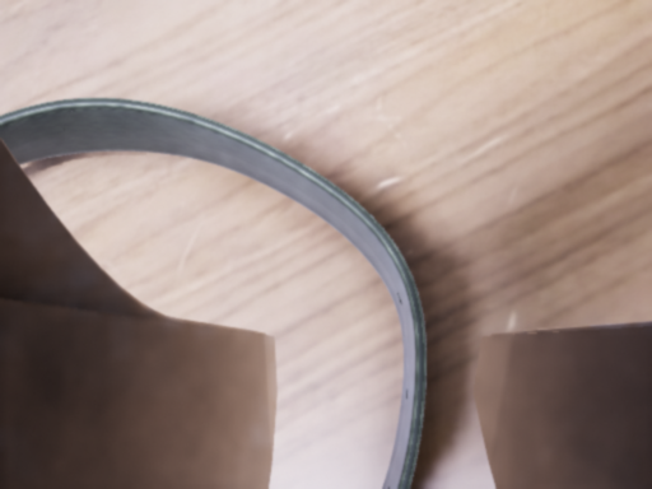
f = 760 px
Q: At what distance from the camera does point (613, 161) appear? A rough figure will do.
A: Maybe 22 centimeters.
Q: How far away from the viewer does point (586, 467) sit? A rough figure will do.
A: Point (586, 467) sits about 7 centimeters away.
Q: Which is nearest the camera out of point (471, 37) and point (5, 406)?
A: Point (5, 406) is closer.
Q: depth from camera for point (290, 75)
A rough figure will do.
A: Its depth is about 24 centimeters.
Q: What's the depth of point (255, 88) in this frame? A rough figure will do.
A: Depth: 24 centimeters.
